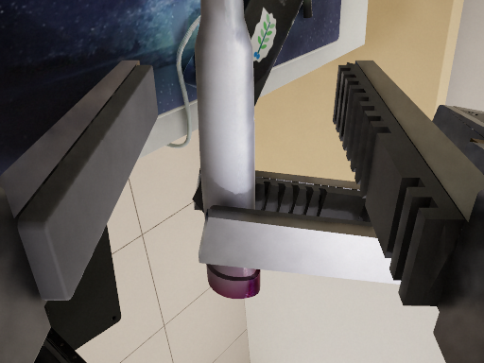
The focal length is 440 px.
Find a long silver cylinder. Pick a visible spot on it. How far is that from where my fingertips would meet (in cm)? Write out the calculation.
Where the fingertips would meet: pixel (246, 90), depth: about 9.3 cm
Long silver cylinder: pixel (216, 140), depth: about 9.6 cm
Ahead = object depth - fingertip depth = 9.6 - 9.3 = 0.3 cm
Right of the fingertips: about -0.6 cm
Down from the fingertips: about 1.0 cm
Straight-line distance = sqrt(ahead^2 + right^2 + down^2) = sqrt(0.3^2 + (-0.6)^2 + 1.0^2) = 1.2 cm
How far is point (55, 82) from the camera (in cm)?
30.3
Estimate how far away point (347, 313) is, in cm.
164.3
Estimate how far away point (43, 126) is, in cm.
30.6
